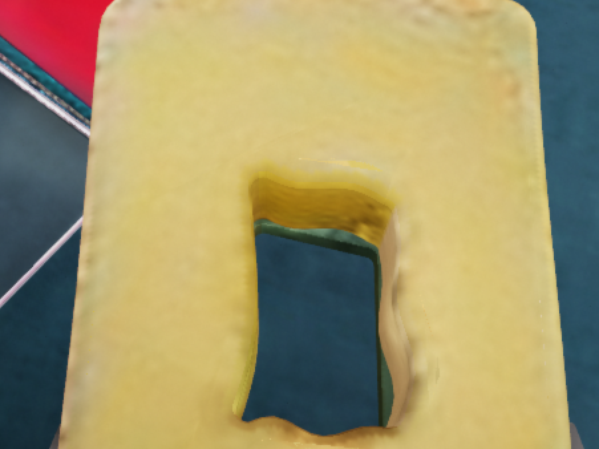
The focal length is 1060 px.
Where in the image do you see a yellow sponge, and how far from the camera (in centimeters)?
(160, 339), 14.7 centimeters

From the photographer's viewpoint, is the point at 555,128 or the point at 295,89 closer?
the point at 295,89

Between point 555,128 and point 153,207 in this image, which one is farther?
point 555,128

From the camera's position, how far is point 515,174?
15.5 centimetres

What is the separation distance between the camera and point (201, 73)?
6.41 inches

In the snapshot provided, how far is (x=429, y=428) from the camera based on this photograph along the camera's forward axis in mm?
142

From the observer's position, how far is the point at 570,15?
0.339m

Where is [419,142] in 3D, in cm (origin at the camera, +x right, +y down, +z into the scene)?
(1.8, -1.2, 15.7)

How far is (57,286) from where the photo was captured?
0.317 meters

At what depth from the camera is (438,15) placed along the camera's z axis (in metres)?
0.165

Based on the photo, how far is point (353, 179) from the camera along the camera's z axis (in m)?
0.157

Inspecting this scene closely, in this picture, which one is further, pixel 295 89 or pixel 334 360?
pixel 334 360

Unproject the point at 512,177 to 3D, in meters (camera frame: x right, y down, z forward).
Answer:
(0.031, -0.007, 0.155)

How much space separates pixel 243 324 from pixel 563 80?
0.215 metres

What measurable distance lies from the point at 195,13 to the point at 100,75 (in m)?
0.018

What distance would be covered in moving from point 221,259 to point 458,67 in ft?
0.155

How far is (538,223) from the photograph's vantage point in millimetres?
152
